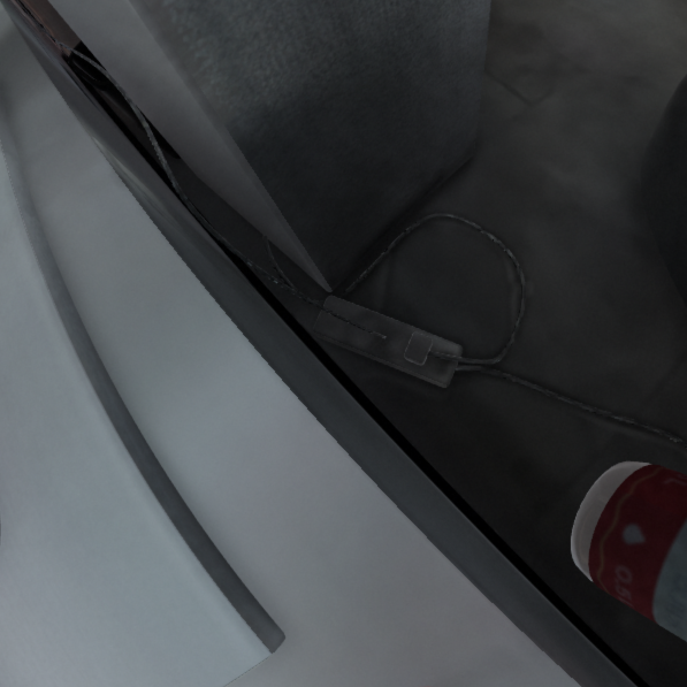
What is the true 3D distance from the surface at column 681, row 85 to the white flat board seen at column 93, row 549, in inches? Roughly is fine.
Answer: 25 inches
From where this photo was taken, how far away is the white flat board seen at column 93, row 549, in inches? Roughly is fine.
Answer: 7 inches
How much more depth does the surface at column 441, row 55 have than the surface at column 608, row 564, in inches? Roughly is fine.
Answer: 9 inches
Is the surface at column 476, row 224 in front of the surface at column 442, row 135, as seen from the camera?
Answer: No
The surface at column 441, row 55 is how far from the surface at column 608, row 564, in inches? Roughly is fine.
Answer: 16 inches
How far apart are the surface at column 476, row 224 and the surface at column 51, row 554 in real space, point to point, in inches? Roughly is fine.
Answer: 22 inches
